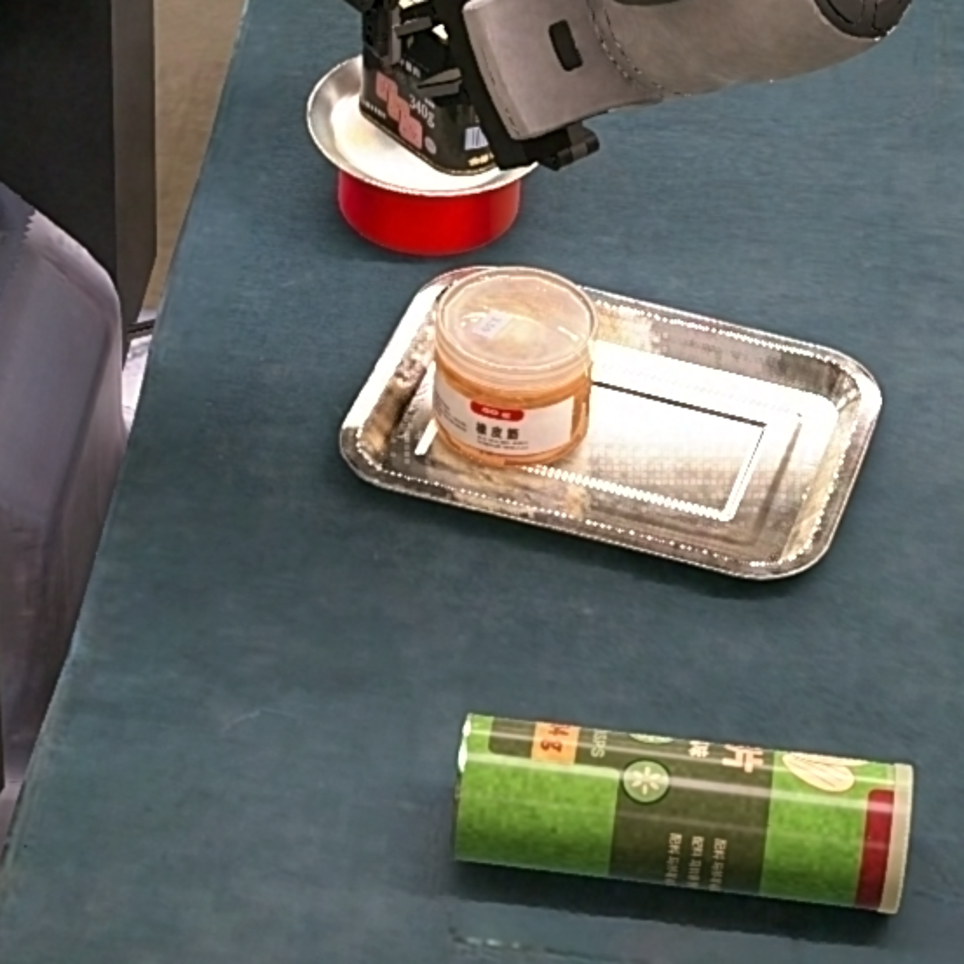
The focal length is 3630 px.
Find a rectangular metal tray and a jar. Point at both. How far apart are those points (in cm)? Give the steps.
Rectangular metal tray: at (691, 466), depth ≈ 187.8 cm
Jar: at (497, 414), depth ≈ 184.0 cm
Gap in the image plane ≈ 10.3 cm
Depth gap = 187.8 - 184.0 = 3.8 cm
Straight-line distance = √(gap in the image plane² + depth gap²) = √(10.3² + 3.8²) = 11.0 cm
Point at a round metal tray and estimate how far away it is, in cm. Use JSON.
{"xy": [346, 131], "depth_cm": 200.8}
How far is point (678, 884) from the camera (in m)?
1.633
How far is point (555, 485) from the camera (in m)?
1.858
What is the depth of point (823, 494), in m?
1.850
